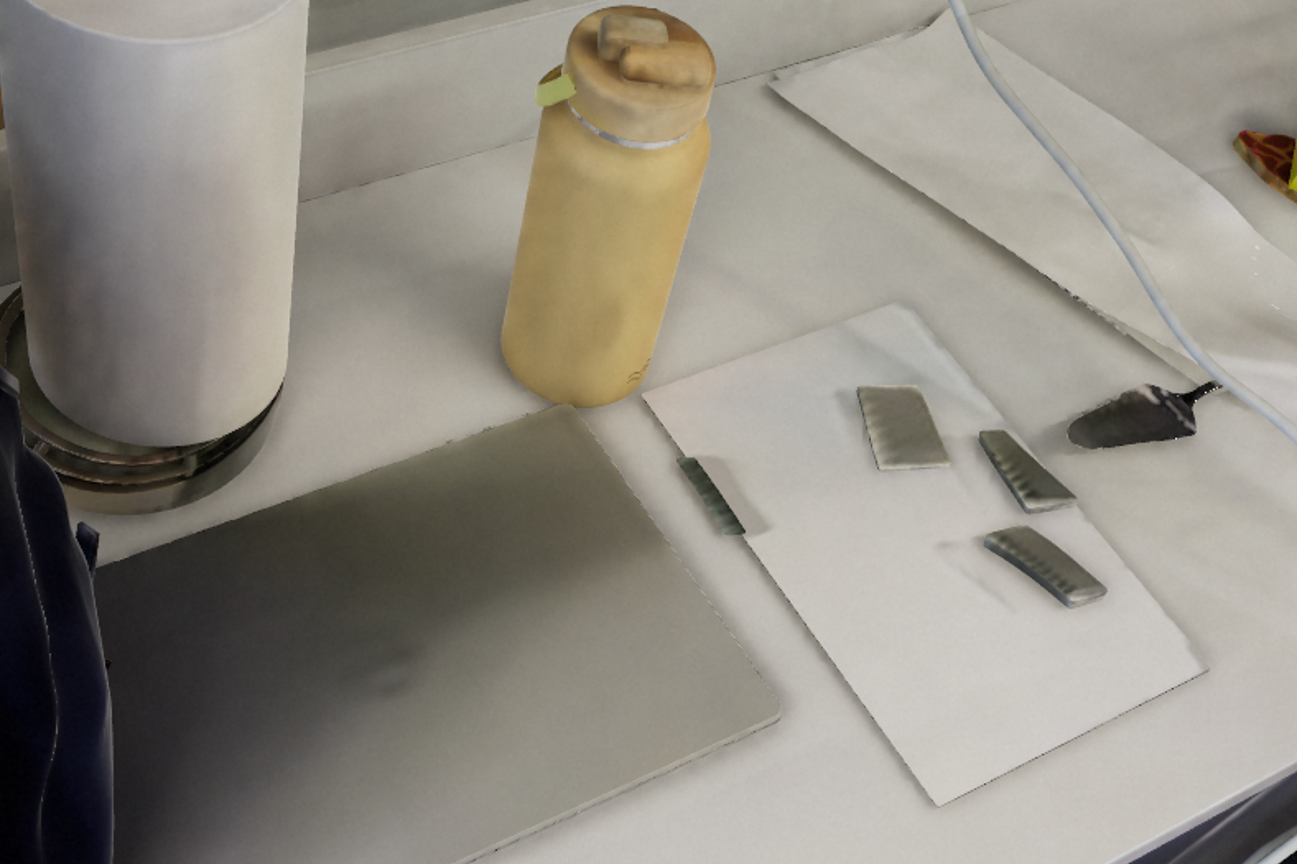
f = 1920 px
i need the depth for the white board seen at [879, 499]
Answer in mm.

1125 mm

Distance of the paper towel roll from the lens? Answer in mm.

887 mm

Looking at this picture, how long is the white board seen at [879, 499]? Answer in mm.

300 mm

